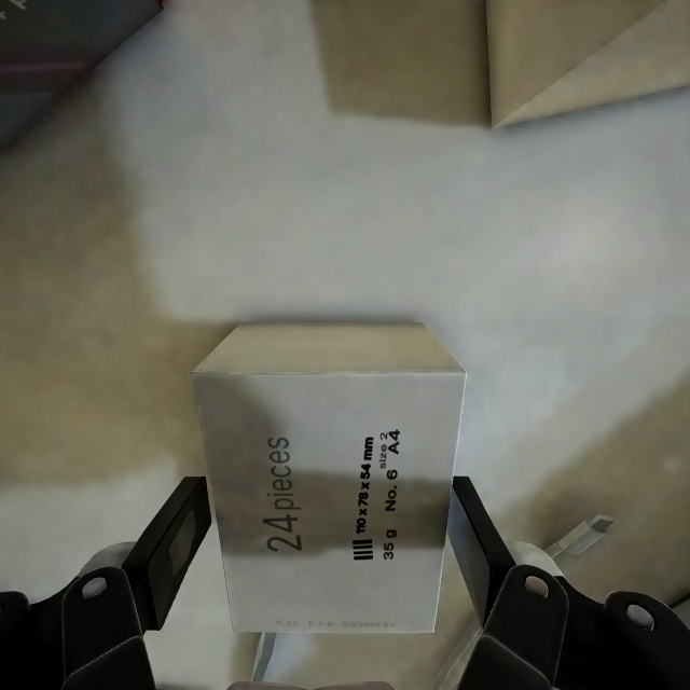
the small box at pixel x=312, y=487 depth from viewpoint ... 4.1 inches
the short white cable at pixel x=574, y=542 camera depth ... 6.5 inches
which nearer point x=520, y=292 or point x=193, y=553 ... point x=193, y=553
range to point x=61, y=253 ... 5.4 inches
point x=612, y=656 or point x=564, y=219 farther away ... point x=564, y=219
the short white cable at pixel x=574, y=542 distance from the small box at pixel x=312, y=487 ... 5.8 inches
